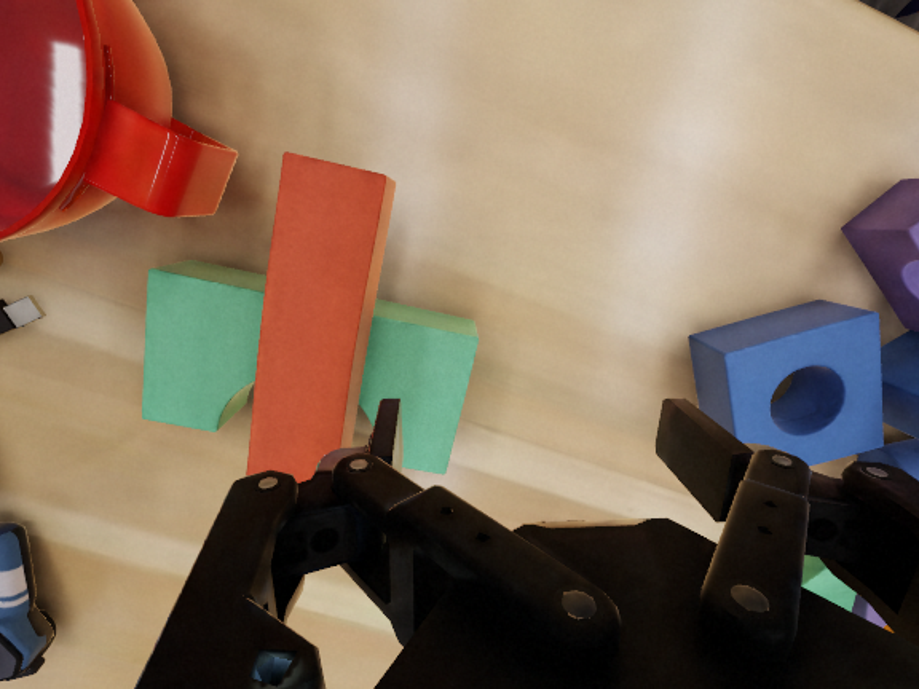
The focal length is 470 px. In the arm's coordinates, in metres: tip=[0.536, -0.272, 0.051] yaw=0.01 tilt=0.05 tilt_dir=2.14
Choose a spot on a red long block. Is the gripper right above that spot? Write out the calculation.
Red long block: at (311, 394)
Going straight down, the gripper lands at: (496, 337)
Gap right in the picture ~ -0.081 m
Gap up in the picture ~ -0.004 m
Picture right, in the arm's axes = (cos(yaw), sin(yaw)) = (cos(0.01), sin(0.01)) = (1.000, 0.010)
Picture up, in the arm's axes = (-sin(yaw), cos(yaw)) = (-0.010, 1.000)
Move = gap right * picture right + gap up * picture up = -0.081 * (1.000, 0.010) + (-0.004) * (-0.010, 1.000) = (-0.081, -0.005) m
Target = tip + move = (0.536, -0.272) + (-0.081, -0.005) = (0.455, -0.277) m
Distance to move = sqrt((-0.081)**2 + (-0.005)**2) = 0.081 m
Lined up (within 0.02 m)? 0.081 >= 0.02, so no
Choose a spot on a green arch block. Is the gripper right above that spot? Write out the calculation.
Green arch block: at (214, 385)
Going straight down, the gripper lands at: (496, 337)
Gap right in the picture ~ -0.137 m
Gap up in the picture ~ -0.015 m
Picture right, in the arm's axes = (cos(yaw), sin(yaw)) = (cos(0.01), sin(0.01)) = (1.000, 0.010)
Picture up, in the arm's axes = (-sin(yaw), cos(yaw)) = (-0.010, 1.000)
Move = gap right * picture right + gap up * picture up = -0.137 * (1.000, 0.010) + (-0.015) * (-0.010, 1.000) = (-0.137, -0.016) m
Target = tip + move = (0.536, -0.272) + (-0.137, -0.016) = (0.399, -0.288) m
Distance to move = sqrt((-0.137)**2 + (-0.016)**2) = 0.138 m
Lined up (within 0.02 m)? 0.138 >= 0.02, so no
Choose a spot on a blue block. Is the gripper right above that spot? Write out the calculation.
Blue block: at (840, 389)
Going straight down, the gripper lands at: (496, 337)
Gap right in the picture ~ 0.173 m
Gap up in the picture ~ -0.017 m
Picture right, in the arm's axes = (cos(yaw), sin(yaw)) = (cos(0.01), sin(0.01)) = (1.000, 0.010)
Picture up, in the arm's axes = (-sin(yaw), cos(yaw)) = (-0.010, 1.000)
Move = gap right * picture right + gap up * picture up = 0.173 * (1.000, 0.010) + (-0.017) * (-0.010, 1.000) = (0.173, -0.015) m
Target = tip + move = (0.536, -0.272) + (0.173, -0.015) = (0.709, -0.287) m
Distance to move = sqrt(0.173**2 + (-0.015)**2) = 0.174 m
Lined up (within 0.02 m)? 0.174 >= 0.02, so no
